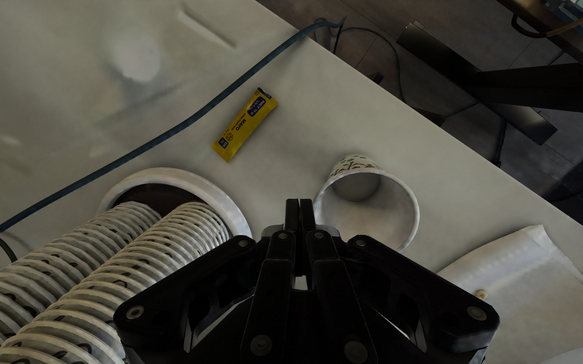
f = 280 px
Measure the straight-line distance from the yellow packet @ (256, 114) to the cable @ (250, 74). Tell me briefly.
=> The distance from the yellow packet @ (256, 114) to the cable @ (250, 74) is 65 mm.
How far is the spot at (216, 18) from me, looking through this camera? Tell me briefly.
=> Seen from the camera, the spot at (216, 18) lies at a depth of 304 mm.
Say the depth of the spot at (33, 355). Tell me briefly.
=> The z-distance from the camera to the spot at (33, 355) is 156 mm.
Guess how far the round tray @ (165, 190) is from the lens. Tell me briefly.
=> The camera sees the round tray @ (165, 190) at a depth of 357 mm.
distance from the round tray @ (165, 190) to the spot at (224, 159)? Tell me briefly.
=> From the round tray @ (165, 190) to the spot at (224, 159) it is 87 mm.
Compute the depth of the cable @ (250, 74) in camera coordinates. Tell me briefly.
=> Relative to the camera, the cable @ (250, 74) sits at a depth of 264 mm.
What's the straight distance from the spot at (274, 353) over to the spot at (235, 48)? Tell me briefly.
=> The Euclidean distance from the spot at (274, 353) to the spot at (235, 48) measures 314 mm.
